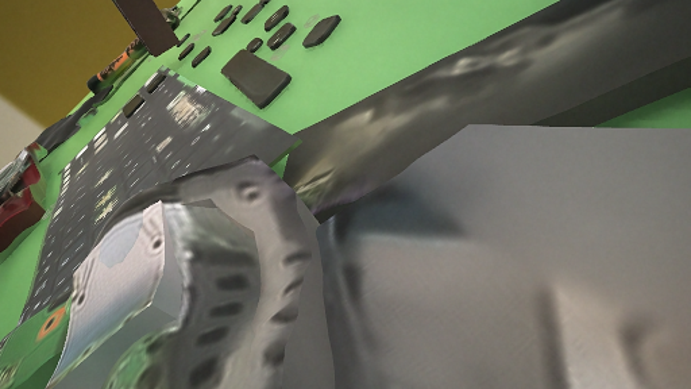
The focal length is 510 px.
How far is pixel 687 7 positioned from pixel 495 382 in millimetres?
67

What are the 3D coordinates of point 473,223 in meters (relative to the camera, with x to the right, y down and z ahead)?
(0.019, 0.004, 0.075)

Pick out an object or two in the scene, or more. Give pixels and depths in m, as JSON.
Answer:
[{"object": "large black keycap", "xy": [262, 81], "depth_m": 0.212}, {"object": "small keycap", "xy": [317, 35], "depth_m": 0.204}, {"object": "orange black screwdriver", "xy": [124, 60], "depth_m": 0.526}]

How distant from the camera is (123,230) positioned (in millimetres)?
101

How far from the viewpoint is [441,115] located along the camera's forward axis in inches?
4.25

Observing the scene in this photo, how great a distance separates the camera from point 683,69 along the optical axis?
2.96 inches

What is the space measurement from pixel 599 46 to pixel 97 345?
0.10 meters

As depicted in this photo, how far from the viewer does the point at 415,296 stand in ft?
0.24

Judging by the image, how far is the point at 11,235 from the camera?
327 mm

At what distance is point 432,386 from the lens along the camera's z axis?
65 mm

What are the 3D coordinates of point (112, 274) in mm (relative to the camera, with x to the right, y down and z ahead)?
(-44, 15, 97)

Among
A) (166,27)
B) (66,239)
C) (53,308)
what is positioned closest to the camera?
(53,308)

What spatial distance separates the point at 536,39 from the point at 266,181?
6.5 centimetres

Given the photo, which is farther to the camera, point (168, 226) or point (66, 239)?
point (66, 239)

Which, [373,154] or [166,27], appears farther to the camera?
[166,27]

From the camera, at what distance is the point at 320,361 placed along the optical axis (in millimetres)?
69

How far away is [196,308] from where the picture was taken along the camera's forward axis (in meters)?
0.09
